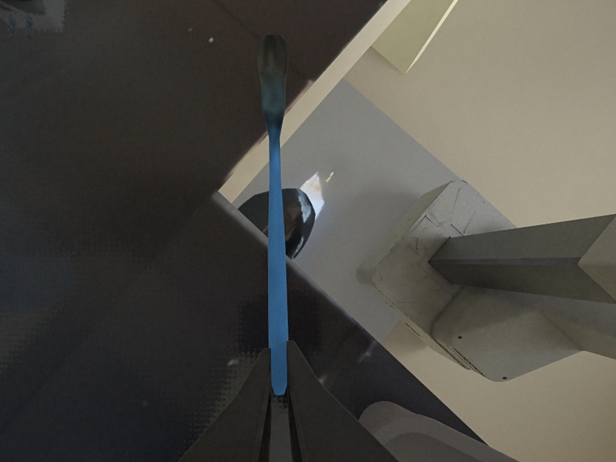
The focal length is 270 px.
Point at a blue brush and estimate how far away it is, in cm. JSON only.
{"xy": [272, 44], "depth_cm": 11.2}
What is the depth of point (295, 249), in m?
0.699
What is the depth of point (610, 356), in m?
0.630
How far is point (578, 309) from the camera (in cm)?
63.5
